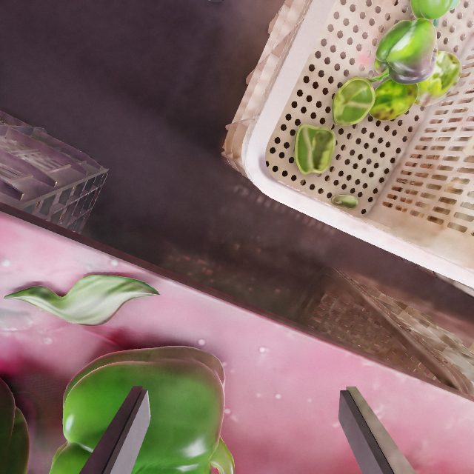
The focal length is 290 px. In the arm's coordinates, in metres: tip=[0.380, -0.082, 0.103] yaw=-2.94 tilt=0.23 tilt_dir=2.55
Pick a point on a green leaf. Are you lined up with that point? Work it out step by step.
Green leaf: pixel (97, 295)
Going straight down, the gripper lands at: (221, 299)
Error right in the picture ≈ -0.078 m
Error up in the picture ≈ 0.013 m
Picture right, in the arm's axes = (cos(yaw), sin(yaw)) = (cos(-2.94), sin(-2.94)) = (-0.980, -0.200)
Picture up, in the arm's axes = (-sin(yaw), cos(yaw)) = (0.200, -0.980)
Move = error right × picture right + error up × picture up = -0.078 × (-0.980, -0.200) + 0.013 × (0.200, -0.980) = (0.079, 0.003) m
Goal = tip + move = (0.380, -0.082) + (0.079, 0.003) = (0.459, -0.079) m
Distance to move = √(0.079² + 0.003²) = 0.079 m
Lined up (within 0.02 m)? 0.079 ≥ 0.02, so no
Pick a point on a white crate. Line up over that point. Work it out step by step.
White crate: pixel (259, 105)
Going straight down, the gripper lands at: (221, 299)
Error right in the picture ≈ 0.049 m
Error up in the picture ≈ 0.134 m
Picture right, in the arm's axes = (cos(yaw), sin(yaw)) = (cos(-2.94), sin(-2.94)) = (-0.980, -0.200)
Picture up, in the arm's axes = (-sin(yaw), cos(yaw)) = (0.200, -0.980)
Move = error right × picture right + error up × picture up = 0.049 × (-0.980, -0.200) + 0.134 × (0.200, -0.980) = (-0.021, -0.141) m
Goal = tip + move = (0.380, -0.082) + (-0.021, -0.141) = (0.359, -0.223) m
Distance to move = √((-0.021)² + (-0.141)²) = 0.143 m
Lined up to begin with (within 0.02 m)? 0.143 ≥ 0.02, so no
